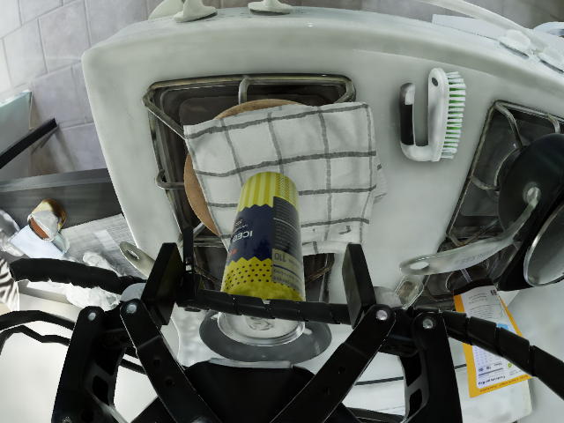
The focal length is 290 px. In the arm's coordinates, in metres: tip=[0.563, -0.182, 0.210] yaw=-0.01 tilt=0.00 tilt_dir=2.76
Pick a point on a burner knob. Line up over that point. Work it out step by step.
Burner knob: at (259, 8)
Where the gripper would land: (269, 148)
Error right in the picture ≈ -0.013 m
Error up in the picture ≈ 0.123 m
Picture right, in the arm's axes = (cos(yaw), sin(yaw)) = (cos(-0.01), sin(-0.01)) = (1.000, -0.010)
Picture up, in the arm's axes = (-sin(yaw), cos(yaw)) = (0.010, 1.000)
Move = error right × picture right + error up × picture up = -0.013 × (1.000, -0.010) + 0.123 × (0.010, 1.000) = (-0.012, 0.123) m
New position = tip + move = (0.563, -0.182) + (-0.012, 0.123) = (0.551, -0.059) m
Length of the move = √((-0.012)² + 0.123²) = 0.124 m
Lined up before moving (within 0.02 m)? 0.124 ≥ 0.02, so no
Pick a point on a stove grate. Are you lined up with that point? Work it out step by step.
Stove grate: at (153, 109)
Where the gripper would land: (269, 148)
Error right in the picture ≈ -0.111 m
Error up in the picture ≈ 0.034 m
Picture right, in the arm's axes = (cos(yaw), sin(yaw)) = (cos(-0.01), sin(-0.01)) = (1.000, -0.010)
Picture up, in the arm's axes = (-sin(yaw), cos(yaw)) = (0.010, 1.000)
Move = error right × picture right + error up × picture up = -0.111 × (1.000, -0.010) + 0.034 × (0.010, 1.000) = (-0.111, 0.035) m
New position = tip + move = (0.563, -0.182) + (-0.111, 0.035) = (0.452, -0.147) m
Length of the move = √((-0.111)² + 0.035²) = 0.116 m
Lined up (within 0.02 m)? 0.116 ≥ 0.02, so no
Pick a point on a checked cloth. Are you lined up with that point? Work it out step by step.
Checked cloth: at (335, 191)
Where the gripper would land: (269, 148)
Error right in the picture ≈ 0.062 m
Error up in the picture ≈ -0.044 m
Picture right, in the arm's axes = (cos(yaw), sin(yaw)) = (cos(-0.01), sin(-0.01)) = (1.000, -0.010)
Picture up, in the arm's axes = (-sin(yaw), cos(yaw)) = (0.010, 1.000)
Move = error right × picture right + error up × picture up = 0.062 × (1.000, -0.010) + (-0.044) × (0.010, 1.000) = (0.062, -0.045) m
New position = tip + move = (0.563, -0.182) + (0.062, -0.045) = (0.625, -0.227) m
Length of the move = √(0.062² + (-0.045)²) = 0.077 m
Lined up (within 0.02 m)? 0.077 ≥ 0.02, so no
